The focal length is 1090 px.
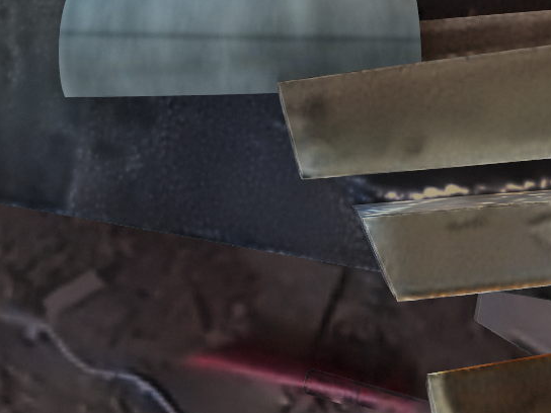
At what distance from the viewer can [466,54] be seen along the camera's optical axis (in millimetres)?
289

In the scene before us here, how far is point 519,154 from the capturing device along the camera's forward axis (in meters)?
0.26

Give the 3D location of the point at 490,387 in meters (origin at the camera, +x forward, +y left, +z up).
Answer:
(0.303, -0.060, -0.050)

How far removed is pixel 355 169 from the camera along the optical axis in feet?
0.84

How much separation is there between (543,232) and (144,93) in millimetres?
111

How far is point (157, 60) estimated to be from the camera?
0.27 m

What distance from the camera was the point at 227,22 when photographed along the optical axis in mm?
276

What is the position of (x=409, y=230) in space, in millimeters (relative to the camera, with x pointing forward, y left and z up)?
(288, -35, -6)

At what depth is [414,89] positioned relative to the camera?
9.98 inches

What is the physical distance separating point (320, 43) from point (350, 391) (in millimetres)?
830

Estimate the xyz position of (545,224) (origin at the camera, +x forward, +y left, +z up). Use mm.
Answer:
(288, -72, -5)

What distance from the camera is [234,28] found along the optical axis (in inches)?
10.82

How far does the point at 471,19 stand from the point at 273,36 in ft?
0.18

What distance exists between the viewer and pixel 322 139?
0.26 m

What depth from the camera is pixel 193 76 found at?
0.27 metres
